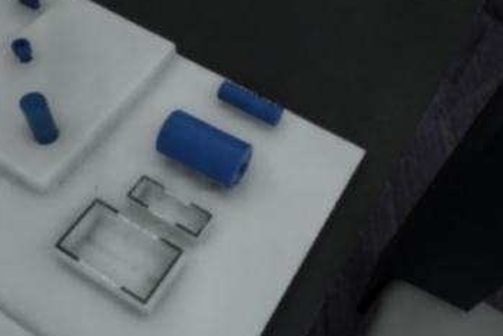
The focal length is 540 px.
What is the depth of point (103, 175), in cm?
37.0
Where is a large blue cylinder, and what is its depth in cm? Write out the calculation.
Pixel: (176, 132)
Edges: (161, 127), (246, 170)
Apparent size = sqrt((246 - 161)^2 + (170 - 127)^2) = 95 px
Actual size: about 6.2 cm
Depth = focal length * actual size / apparent size = 540 * 6.2 / 95 = 35.2 cm
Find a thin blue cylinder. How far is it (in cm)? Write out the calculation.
Pixel: (225, 94)
Edges: (219, 88), (280, 118)
Apparent size = sqrt((280 - 219)^2 + (118 - 88)^2) = 68 px
Actual size: about 5.1 cm
Depth = focal length * actual size / apparent size = 540 * 5.1 / 68 = 40.5 cm
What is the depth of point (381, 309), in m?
0.88
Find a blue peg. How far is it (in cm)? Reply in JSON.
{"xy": [30, 109], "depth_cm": 33.4}
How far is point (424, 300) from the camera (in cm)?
88.7
